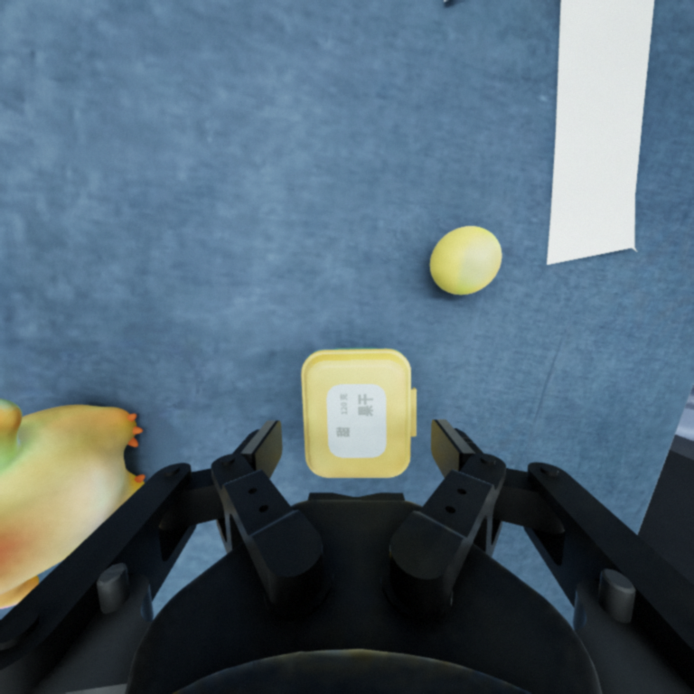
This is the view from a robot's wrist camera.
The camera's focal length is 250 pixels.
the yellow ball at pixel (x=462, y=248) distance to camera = 17.2 cm
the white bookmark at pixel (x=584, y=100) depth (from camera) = 19.8 cm
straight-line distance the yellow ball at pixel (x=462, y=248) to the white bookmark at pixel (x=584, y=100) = 16.9 cm
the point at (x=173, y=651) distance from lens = 4.4 cm
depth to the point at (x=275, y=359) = 23.5 cm
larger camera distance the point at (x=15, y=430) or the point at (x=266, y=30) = the point at (x=266, y=30)
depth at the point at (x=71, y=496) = 18.6 cm
